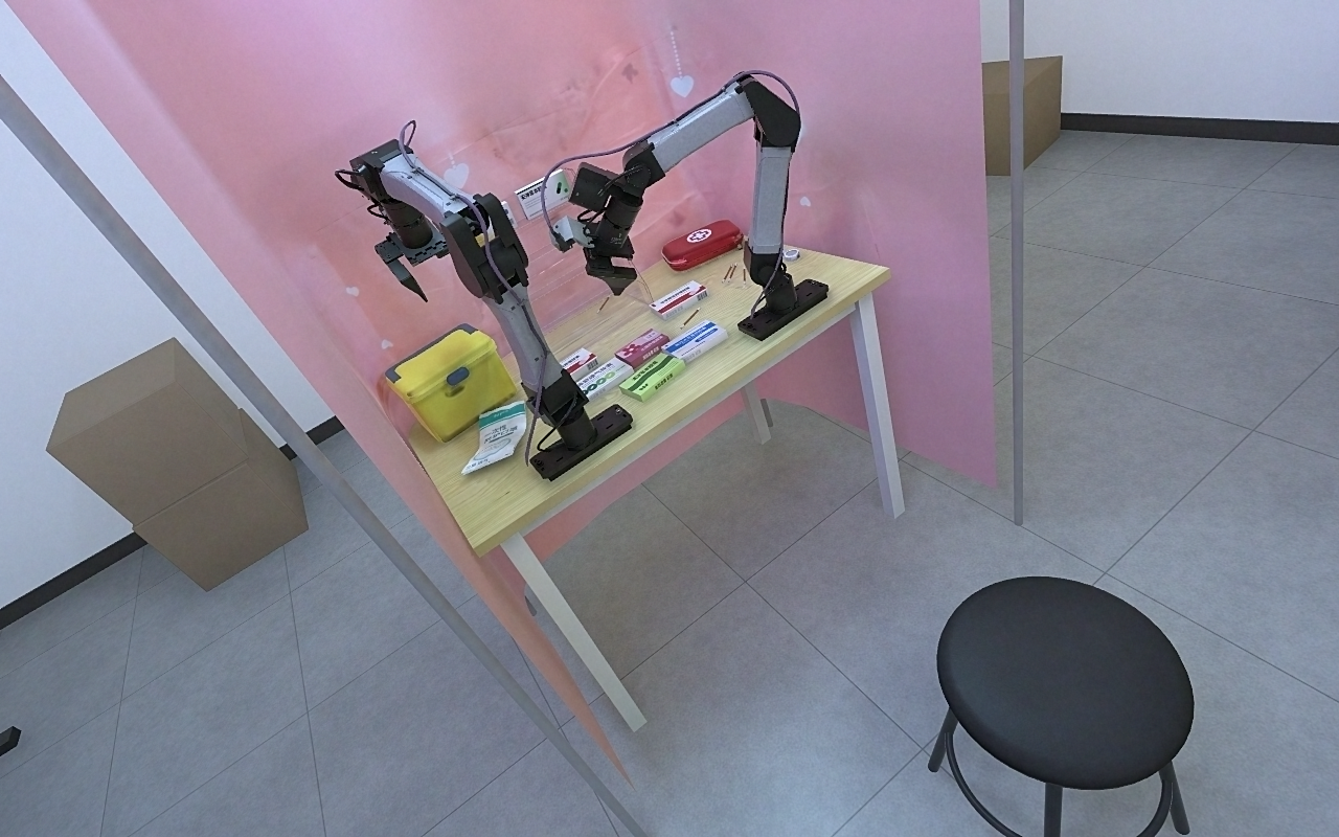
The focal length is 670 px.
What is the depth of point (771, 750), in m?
1.464
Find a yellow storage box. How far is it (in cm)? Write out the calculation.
Pixel: (464, 384)
Edges: (411, 410), (495, 351)
Span in the image = sqrt((495 - 411)**2 + (410 - 351)**2) = 103 px
Actual span ~ 21.1 cm
Depth = focal length * actual span / span in the image = 670 * 21.1 / 103 = 137.3 cm
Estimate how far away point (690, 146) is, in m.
1.156
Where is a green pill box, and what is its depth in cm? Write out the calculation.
Pixel: (673, 365)
Edges: (628, 396), (677, 357)
Span in the image = sqrt((677 - 628)**2 + (396 - 357)**2) = 63 px
Actual span ~ 12.7 cm
Depth = focal length * actual span / span in the image = 670 * 12.7 / 63 = 135.1 cm
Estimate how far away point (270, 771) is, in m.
1.844
